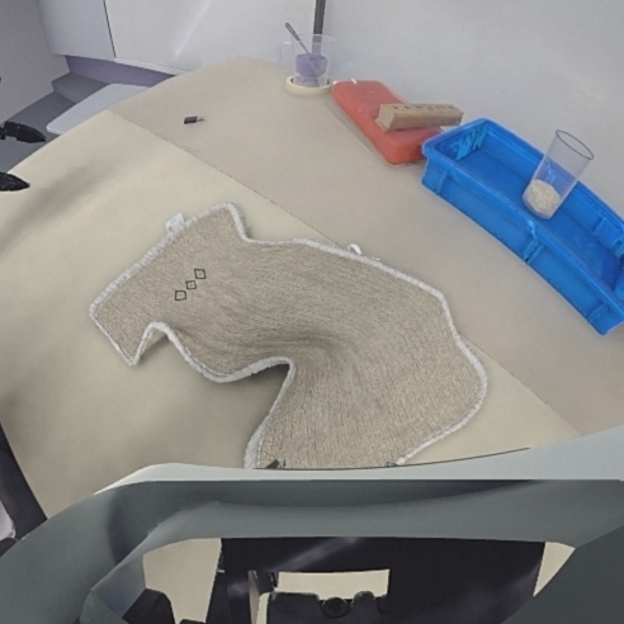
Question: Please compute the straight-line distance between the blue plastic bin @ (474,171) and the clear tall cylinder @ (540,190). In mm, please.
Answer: 114 millimetres.

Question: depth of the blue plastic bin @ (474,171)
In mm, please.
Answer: 468 millimetres.

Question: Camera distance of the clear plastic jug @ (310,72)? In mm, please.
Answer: 536 millimetres.

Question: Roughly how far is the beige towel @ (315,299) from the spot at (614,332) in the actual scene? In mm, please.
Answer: 416 millimetres.

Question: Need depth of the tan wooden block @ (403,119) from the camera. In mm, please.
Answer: 427 millimetres.

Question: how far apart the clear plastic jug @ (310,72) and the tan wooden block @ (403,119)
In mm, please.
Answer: 251 millimetres.

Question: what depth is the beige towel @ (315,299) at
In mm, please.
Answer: 302 millimetres.

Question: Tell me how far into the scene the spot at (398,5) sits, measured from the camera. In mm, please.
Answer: 469 millimetres.

